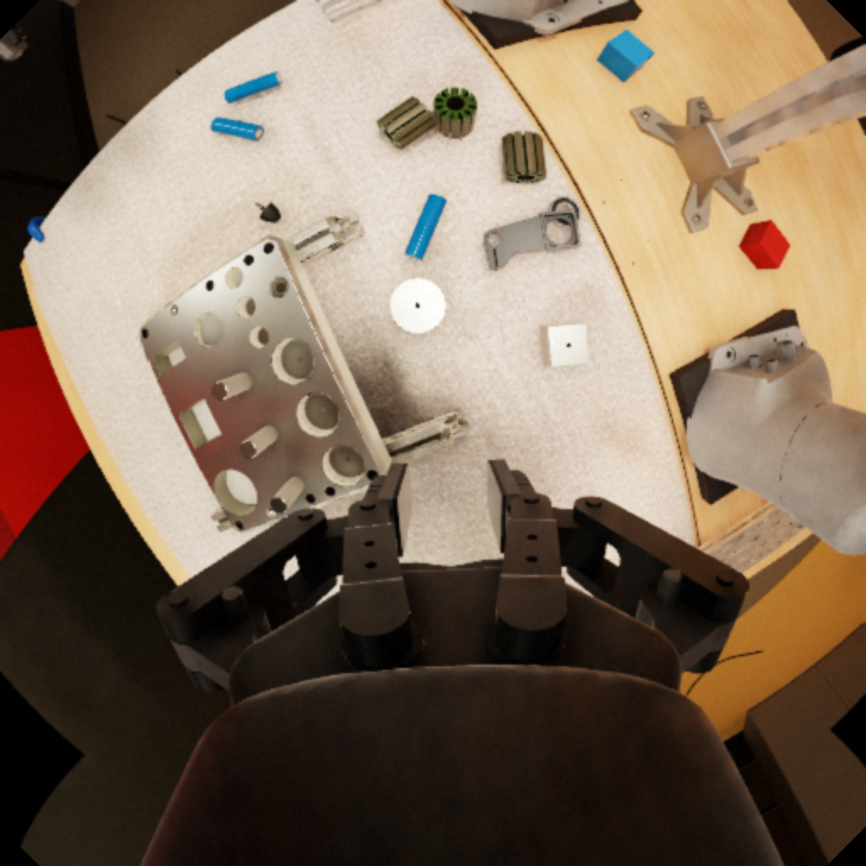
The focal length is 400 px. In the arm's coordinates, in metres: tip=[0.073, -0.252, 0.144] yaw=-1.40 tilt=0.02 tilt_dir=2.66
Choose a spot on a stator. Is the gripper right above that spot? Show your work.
Stator: pixel (459, 107)
Where the gripper would land: (447, 384)
Error right in the picture ≈ 0.024 m
Error up in the picture ≈ 0.275 m
Picture right, in the arm's axes = (cos(yaw), sin(yaw)) = (cos(-1.40), sin(-1.40)) = (0.170, -0.985)
Picture up, in the arm's axes = (-sin(yaw), cos(yaw)) = (0.985, 0.170)
Move = error right × picture right + error up × picture up = 0.024 × (0.170, -0.985) + 0.275 × (0.985, 0.170) = (0.275, 0.023) m
New position = tip + move = (0.073, -0.252) + (0.275, 0.023) = (0.348, -0.229) m
Distance to move = √(0.275² + 0.023²) = 0.276 m
Lined up (within 0.02 m)? 0.276 ≥ 0.02, so no
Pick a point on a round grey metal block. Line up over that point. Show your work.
Round grey metal block: pixel (422, 298)
Where the gripper would land: (447, 384)
Error right in the picture ≈ -0.019 m
Error up in the picture ≈ 0.083 m
Picture right, in the arm's axes = (cos(yaw), sin(yaw)) = (cos(-1.40), sin(-1.40)) = (0.170, -0.985)
Picture up, in the arm's axes = (-sin(yaw), cos(yaw)) = (0.985, 0.170)
Move = error right × picture right + error up × picture up = -0.019 × (0.170, -0.985) + 0.083 × (0.985, 0.170) = (0.079, 0.033) m
New position = tip + move = (0.073, -0.252) + (0.079, 0.033) = (0.152, -0.219) m
Distance to move = √(0.079² + 0.033²) = 0.086 m
Already lined up (within 0.02 m)? 0.086 ≥ 0.02, so no
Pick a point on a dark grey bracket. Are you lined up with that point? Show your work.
Dark grey bracket: pixel (533, 232)
Where the gripper would land: (447, 384)
Error right in the picture ≈ 0.086 m
Error up in the picture ≈ 0.144 m
Picture right, in the arm's axes = (cos(yaw), sin(yaw)) = (cos(-1.40), sin(-1.40)) = (0.170, -0.985)
Picture up, in the arm's axes = (-sin(yaw), cos(yaw)) = (0.985, 0.170)
Move = error right × picture right + error up × picture up = 0.086 × (0.170, -0.985) + 0.144 × (0.985, 0.170) = (0.156, -0.060) m
New position = tip + move = (0.073, -0.252) + (0.156, -0.060) = (0.229, -0.312) m
Distance to move = √(0.156² + (-0.060)²) = 0.167 m
Lined up (within 0.02 m)? 0.167 ≥ 0.02, so no
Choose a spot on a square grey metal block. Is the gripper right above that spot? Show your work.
Square grey metal block: pixel (567, 339)
Where the gripper would land: (447, 384)
Error right in the picture ≈ 0.110 m
Error up in the picture ≈ 0.044 m
Picture right, in the arm's axes = (cos(yaw), sin(yaw)) = (cos(-1.40), sin(-1.40)) = (0.170, -0.985)
Picture up, in the arm's axes = (-sin(yaw), cos(yaw)) = (0.985, 0.170)
Move = error right × picture right + error up × picture up = 0.110 × (0.170, -0.985) + 0.044 × (0.985, 0.170) = (0.062, -0.101) m
New position = tip + move = (0.073, -0.252) + (0.062, -0.101) = (0.135, -0.353) m
Distance to move = √(0.062² + (-0.101)²) = 0.119 m
Lined up (within 0.02 m)? 0.119 ≥ 0.02, so no
